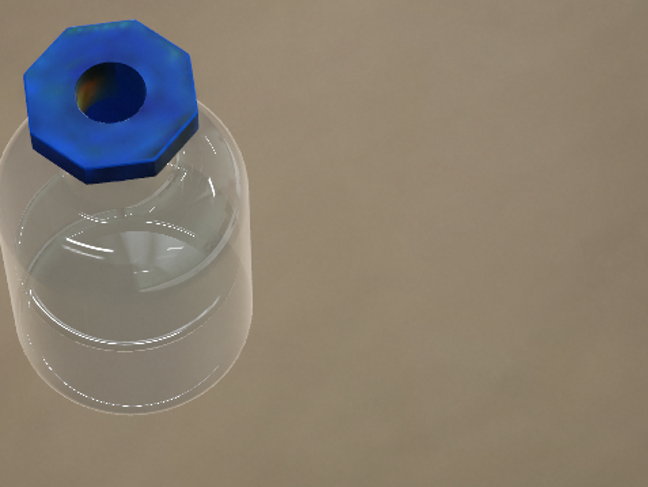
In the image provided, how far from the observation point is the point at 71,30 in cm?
61.0

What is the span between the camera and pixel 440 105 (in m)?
0.72

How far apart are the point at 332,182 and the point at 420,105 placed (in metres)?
0.03

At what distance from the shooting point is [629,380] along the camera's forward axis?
2.236 feet

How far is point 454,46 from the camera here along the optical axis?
28.57 inches

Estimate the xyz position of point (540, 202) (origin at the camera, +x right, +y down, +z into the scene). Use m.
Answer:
(0.051, -0.010, 0.704)

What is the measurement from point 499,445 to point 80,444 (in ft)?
0.31

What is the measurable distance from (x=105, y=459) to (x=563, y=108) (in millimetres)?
143

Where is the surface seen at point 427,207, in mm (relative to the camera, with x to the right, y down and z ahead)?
(25, -9, 704)

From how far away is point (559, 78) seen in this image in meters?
0.72

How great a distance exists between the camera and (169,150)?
0.60 m

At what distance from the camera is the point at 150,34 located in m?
0.61

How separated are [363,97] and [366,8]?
26 millimetres

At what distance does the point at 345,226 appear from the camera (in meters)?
0.70

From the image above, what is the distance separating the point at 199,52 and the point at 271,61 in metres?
0.02

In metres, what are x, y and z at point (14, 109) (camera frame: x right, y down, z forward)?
(-0.075, -0.033, 0.716)

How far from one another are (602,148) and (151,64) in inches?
5.81

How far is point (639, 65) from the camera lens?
0.72 meters

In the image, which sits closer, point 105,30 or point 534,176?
point 105,30
